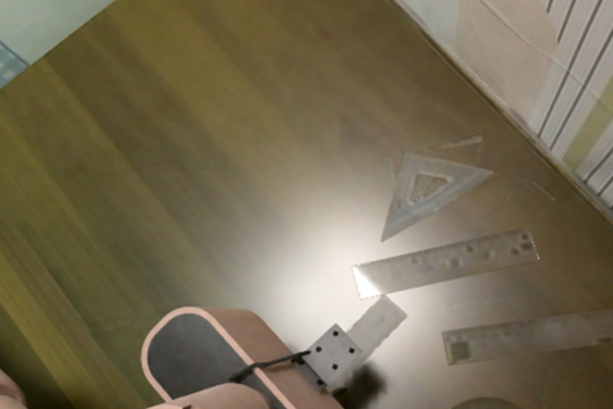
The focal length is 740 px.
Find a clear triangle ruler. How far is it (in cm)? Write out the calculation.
Pixel: (453, 190)
Opposite edges: (407, 150), (440, 209)
Span in pixels = √((440 - 407)² + (209 - 150)²) = 68 px
Real span ≈ 6.2 cm
Depth = focal length × real span / span in pixels = 740 × 6.2 / 68 = 67.5 cm
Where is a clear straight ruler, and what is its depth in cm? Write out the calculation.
Pixel: (602, 326)
Opposite edges: (536, 318), (541, 353)
Span in pixels = √((541 - 536)² + (353 - 318)²) = 35 px
Real span ≈ 2.9 cm
Depth = focal length × real span / span in pixels = 740 × 2.9 / 35 = 61.3 cm
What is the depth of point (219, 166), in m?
0.680
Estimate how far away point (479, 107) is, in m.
0.678
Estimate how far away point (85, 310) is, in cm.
65.4
